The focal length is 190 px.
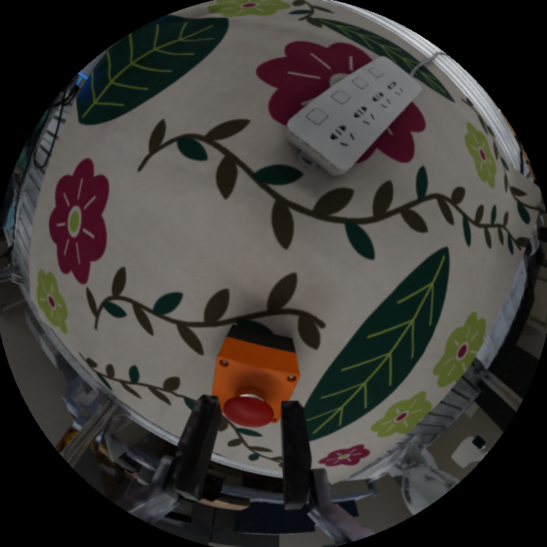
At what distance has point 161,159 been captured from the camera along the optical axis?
162 millimetres

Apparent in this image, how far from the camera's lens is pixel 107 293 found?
0.641ft

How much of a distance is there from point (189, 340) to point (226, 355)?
0.295ft

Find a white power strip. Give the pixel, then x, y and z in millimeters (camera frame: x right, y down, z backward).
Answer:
(330, 138), at (51, -121, -139)

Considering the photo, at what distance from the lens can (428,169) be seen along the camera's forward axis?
16.5 cm

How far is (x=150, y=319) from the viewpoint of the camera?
7.99 inches

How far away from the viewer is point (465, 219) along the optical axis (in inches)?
6.91

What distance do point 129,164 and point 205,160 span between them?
0.108m

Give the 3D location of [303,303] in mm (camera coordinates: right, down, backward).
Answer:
(31, 31, -198)

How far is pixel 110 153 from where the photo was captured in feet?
0.518

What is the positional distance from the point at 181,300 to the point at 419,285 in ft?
0.947

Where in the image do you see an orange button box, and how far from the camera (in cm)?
(248,373), 14.5 cm

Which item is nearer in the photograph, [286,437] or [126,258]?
[286,437]

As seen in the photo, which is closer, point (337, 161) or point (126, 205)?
point (337, 161)

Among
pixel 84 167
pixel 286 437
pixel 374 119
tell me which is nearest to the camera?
pixel 286 437

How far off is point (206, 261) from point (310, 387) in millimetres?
205

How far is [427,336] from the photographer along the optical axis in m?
0.211

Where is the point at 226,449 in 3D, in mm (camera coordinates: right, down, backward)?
(-95, 353, -266)

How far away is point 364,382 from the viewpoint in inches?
8.86
